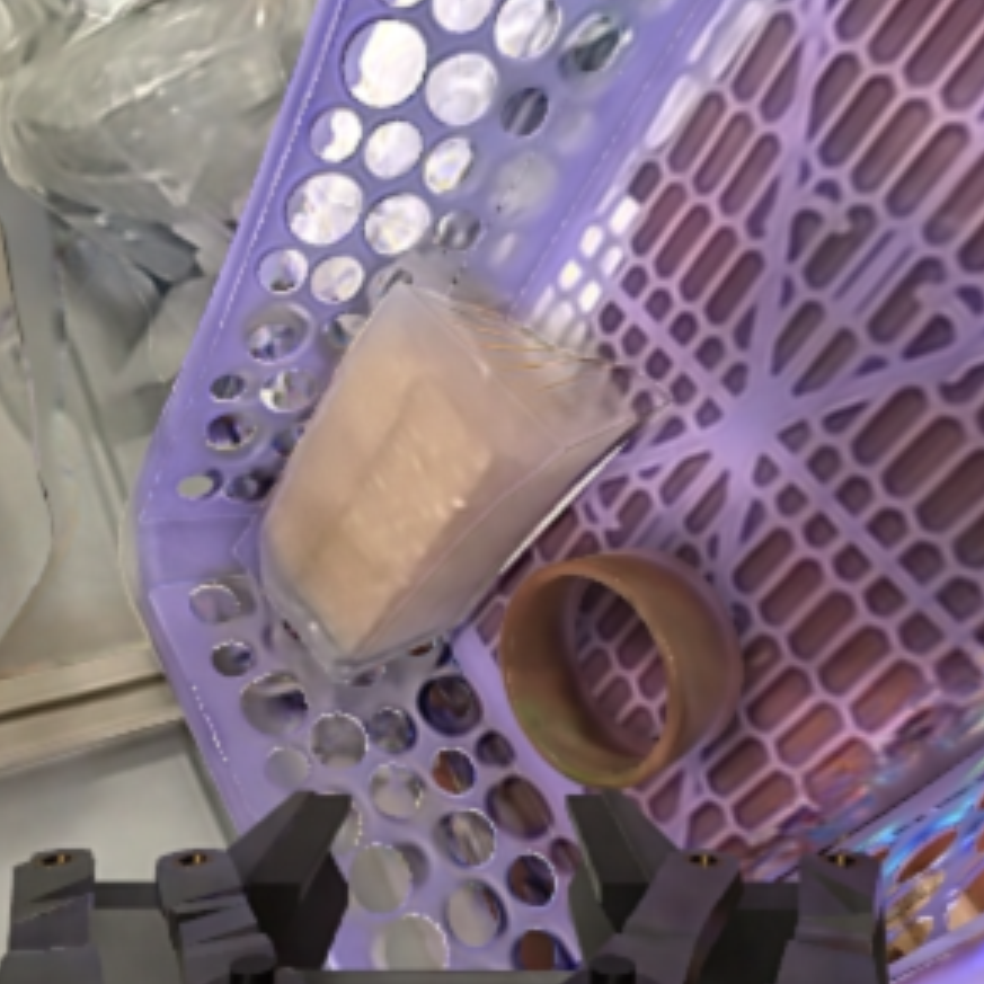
In this photo, of the purple plastic basket at x=931, y=492 and the plastic-wrapped package at x=464, y=397, the one closer to the camera is the purple plastic basket.
To fit around the plastic-wrapped package at x=464, y=397, the fingers should spread 11.9 cm.
The span of the tape roll from edge to edge is 9.5 cm.
A string stretched from the purple plastic basket at x=931, y=492 to the plastic-wrapped package at x=464, y=397 would measure 16.5 cm.
The distance between the lens and the tape roll is 36.5 cm.
At full length, the plastic-wrapped package at x=464, y=397 measures close to 18.1 cm.
